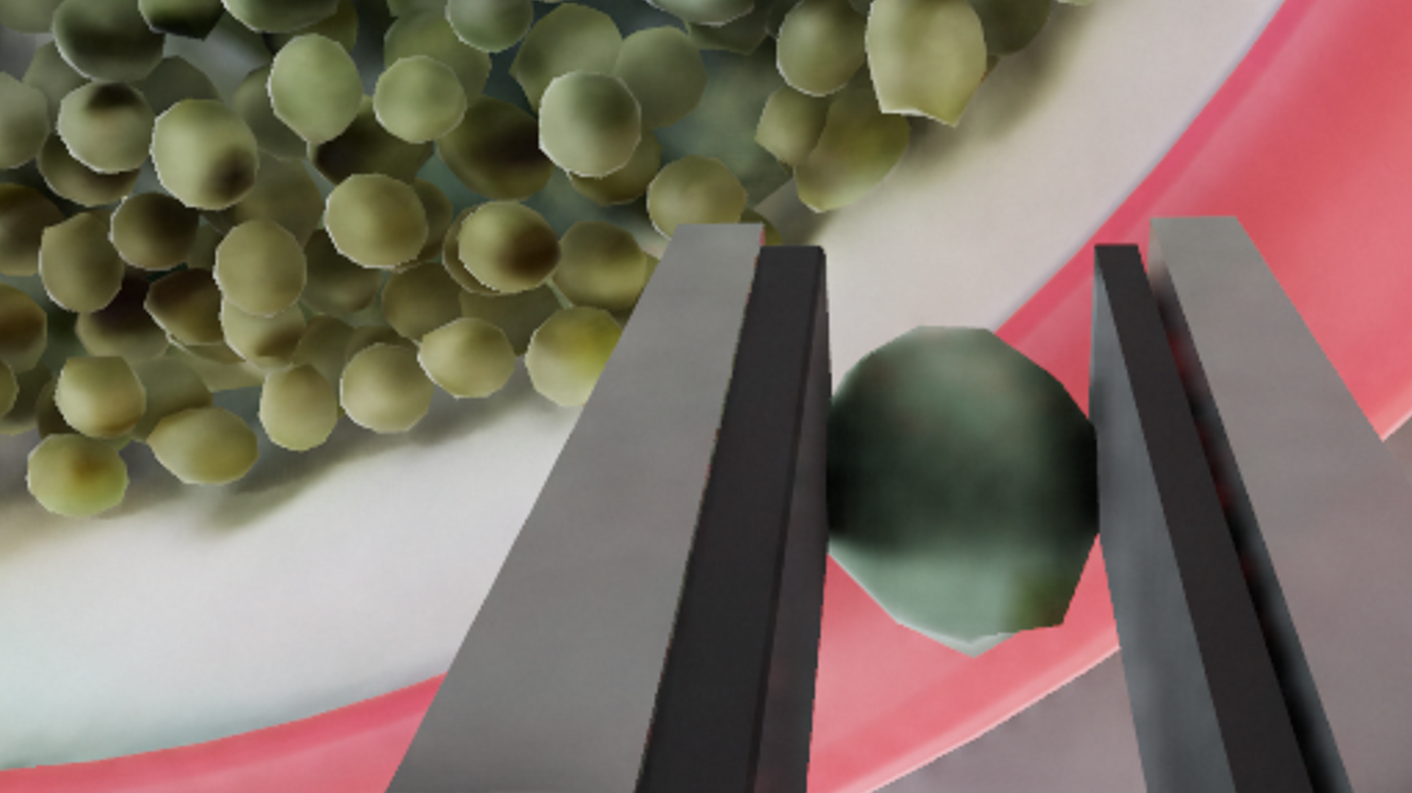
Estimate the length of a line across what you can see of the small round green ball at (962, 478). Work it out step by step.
Physical size ≈ 1.5 cm
Edges: (962, 326), (962, 651)
Apparent size = 651 - 326 = 325 px
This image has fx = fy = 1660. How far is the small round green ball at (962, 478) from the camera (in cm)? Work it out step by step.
Distance from the camera = focal length * physical size / apparent size = 1660 * 1.5 / 325 = 7.7 cm
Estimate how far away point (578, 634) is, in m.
0.049
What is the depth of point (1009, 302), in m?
0.145
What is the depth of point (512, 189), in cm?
18.6
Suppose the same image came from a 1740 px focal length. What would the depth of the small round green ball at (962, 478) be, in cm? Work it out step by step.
Distance from the camera = focal length * physical size / apparent size = 1740 * 1.5 / 325 = 8.0 cm
